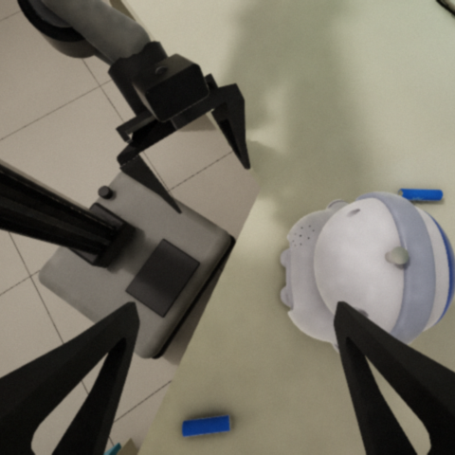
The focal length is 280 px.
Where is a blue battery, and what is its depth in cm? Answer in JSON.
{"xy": [217, 427], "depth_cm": 28.6}
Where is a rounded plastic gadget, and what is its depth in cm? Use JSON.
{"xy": [407, 245], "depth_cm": 15.7}
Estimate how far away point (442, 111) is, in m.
0.389
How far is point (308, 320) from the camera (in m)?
0.234
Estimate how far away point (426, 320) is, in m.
0.159
